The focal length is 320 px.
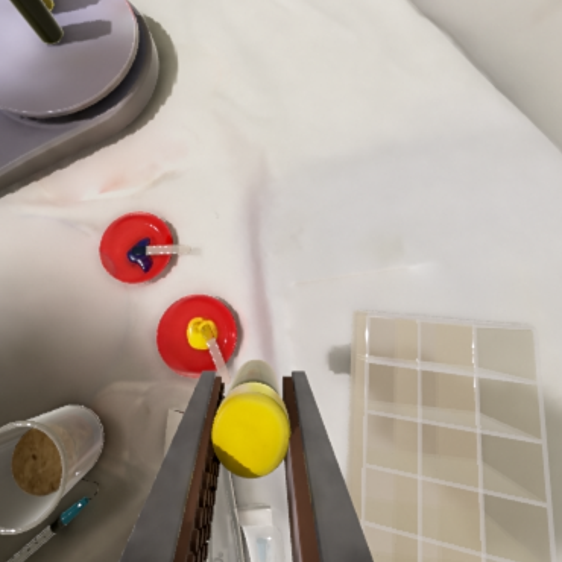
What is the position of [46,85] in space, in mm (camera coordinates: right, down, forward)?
(-188, -158, 226)

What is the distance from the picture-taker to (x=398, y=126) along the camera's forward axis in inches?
11.20

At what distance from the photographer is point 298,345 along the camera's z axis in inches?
9.26

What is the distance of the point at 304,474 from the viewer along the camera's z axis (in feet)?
0.248

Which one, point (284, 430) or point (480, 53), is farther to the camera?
point (480, 53)

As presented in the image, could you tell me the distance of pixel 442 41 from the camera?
0.972 feet

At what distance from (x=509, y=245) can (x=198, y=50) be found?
0.323m

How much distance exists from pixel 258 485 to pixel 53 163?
30.6cm

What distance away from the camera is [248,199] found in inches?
10.47

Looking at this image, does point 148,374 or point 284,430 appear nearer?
point 284,430

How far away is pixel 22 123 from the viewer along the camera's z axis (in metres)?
0.237

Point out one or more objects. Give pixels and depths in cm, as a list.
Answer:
- clear plastic cup (2, 508): 19.8 cm
- red dish (129, 231): 25.8 cm
- lilac kitchen scale (22, 97): 22.4 cm

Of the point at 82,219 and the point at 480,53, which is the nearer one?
the point at 82,219

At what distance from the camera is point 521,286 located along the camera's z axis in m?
0.261

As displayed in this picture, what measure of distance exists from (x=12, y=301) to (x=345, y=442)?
0.274m

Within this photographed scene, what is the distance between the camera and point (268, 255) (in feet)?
0.801

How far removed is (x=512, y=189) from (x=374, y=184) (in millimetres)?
117

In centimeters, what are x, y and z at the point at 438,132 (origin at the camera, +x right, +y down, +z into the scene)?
(14.0, -13.9, 28.6)
